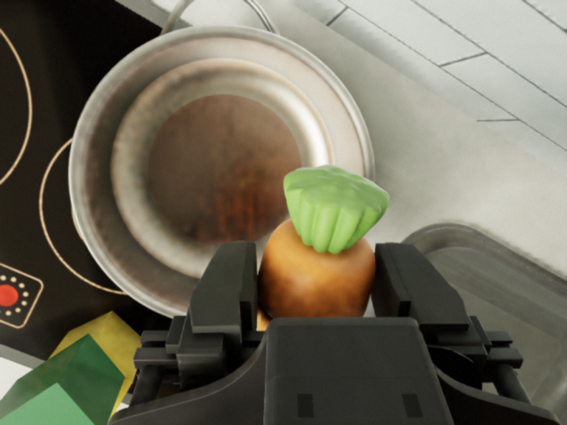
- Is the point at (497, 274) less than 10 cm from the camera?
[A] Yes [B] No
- [B]
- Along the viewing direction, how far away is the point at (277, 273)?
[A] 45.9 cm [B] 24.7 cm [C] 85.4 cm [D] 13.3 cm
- [D]
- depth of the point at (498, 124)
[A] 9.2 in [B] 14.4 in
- [A]
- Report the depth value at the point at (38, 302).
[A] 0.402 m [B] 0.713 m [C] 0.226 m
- [C]
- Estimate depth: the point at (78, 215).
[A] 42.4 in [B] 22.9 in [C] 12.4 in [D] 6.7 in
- [D]
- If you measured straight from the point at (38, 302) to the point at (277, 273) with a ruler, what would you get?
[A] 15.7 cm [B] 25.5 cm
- [A]
